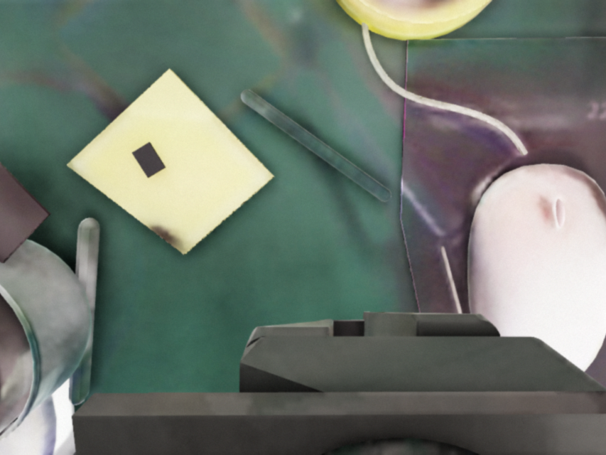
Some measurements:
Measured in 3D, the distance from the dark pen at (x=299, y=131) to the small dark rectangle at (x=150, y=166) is 79 mm.
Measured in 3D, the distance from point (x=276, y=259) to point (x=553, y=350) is 144 mm.
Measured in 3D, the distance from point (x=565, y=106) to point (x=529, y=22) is 47 mm.
